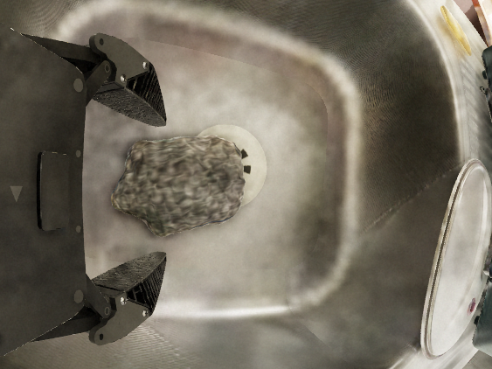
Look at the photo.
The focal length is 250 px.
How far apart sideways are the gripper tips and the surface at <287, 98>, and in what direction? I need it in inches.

3.8 right

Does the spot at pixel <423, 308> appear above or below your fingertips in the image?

below

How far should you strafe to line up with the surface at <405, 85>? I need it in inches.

9.0 right

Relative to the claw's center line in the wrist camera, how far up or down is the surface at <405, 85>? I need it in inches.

4.4 up

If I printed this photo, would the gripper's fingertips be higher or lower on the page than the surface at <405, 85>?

lower

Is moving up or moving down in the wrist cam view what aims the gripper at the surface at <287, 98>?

up

